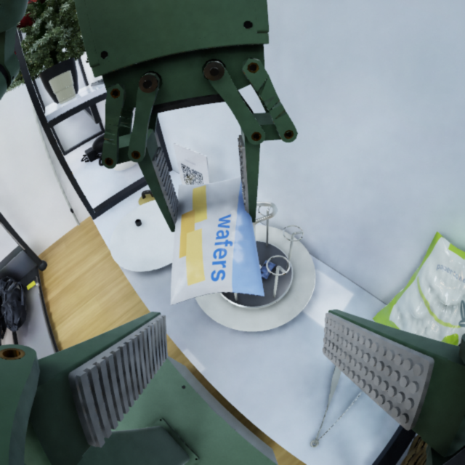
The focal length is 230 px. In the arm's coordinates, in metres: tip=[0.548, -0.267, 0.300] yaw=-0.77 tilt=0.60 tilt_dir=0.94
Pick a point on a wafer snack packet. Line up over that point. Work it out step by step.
Wafer snack packet: at (220, 252)
Where the gripper would land: (253, 382)
Offset right in the picture: about -0.015 m
Offset up in the picture: about 0.059 m
Picture right, in the arm's axes = (cos(yaw), sin(yaw)) = (cos(-0.77), sin(-0.77)) = (0.718, -0.696)
Picture up, in the arm's axes = (-sin(yaw), cos(yaw)) = (0.696, 0.718)
Move = offset right * picture right + offset up * picture up = -0.015 * (0.718, -0.696) + 0.059 * (0.696, 0.718) = (0.030, 0.053) m
Target = tip + move = (0.548, -0.267) + (0.030, 0.053) = (0.578, -0.214) m
Length of the move = sqrt(0.030^2 + 0.053^2) = 0.061 m
Lined up already (within 0.02 m)? 0.061 >= 0.02, so no
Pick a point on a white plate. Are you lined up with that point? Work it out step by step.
White plate: at (298, 289)
Where the gripper would land: (253, 382)
Offset right in the picture: about 0.103 m
Offset up in the picture: about 0.184 m
Picture right, in the arm's axes = (cos(yaw), sin(yaw)) = (cos(-0.77), sin(-0.77)) = (0.718, -0.696)
Picture up, in the arm's axes = (-sin(yaw), cos(yaw)) = (0.696, 0.718)
Move = offset right * picture right + offset up * picture up = 0.103 * (0.718, -0.696) + 0.184 * (0.696, 0.718) = (0.202, 0.060) m
Target = tip + move = (0.548, -0.267) + (0.202, 0.060) = (0.750, -0.207) m
Length of the move = sqrt(0.202^2 + 0.060^2) = 0.211 m
Lined up (within 0.02 m)? 0.211 >= 0.02, so no
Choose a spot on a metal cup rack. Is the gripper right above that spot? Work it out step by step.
Metal cup rack: at (280, 272)
Where the gripper would land: (253, 382)
Offset right in the picture: about 0.068 m
Offset up in the picture: about 0.226 m
Picture right, in the arm's axes = (cos(yaw), sin(yaw)) = (cos(-0.77), sin(-0.77)) = (0.718, -0.696)
Picture up, in the arm's axes = (-sin(yaw), cos(yaw)) = (0.696, 0.718)
Move = offset right * picture right + offset up * picture up = 0.068 * (0.718, -0.696) + 0.226 * (0.696, 0.718) = (0.206, 0.115) m
Target = tip + move = (0.548, -0.267) + (0.206, 0.115) = (0.754, -0.152) m
Length of the move = sqrt(0.206^2 + 0.115^2) = 0.236 m
Lined up (within 0.02 m)? 0.236 >= 0.02, so no
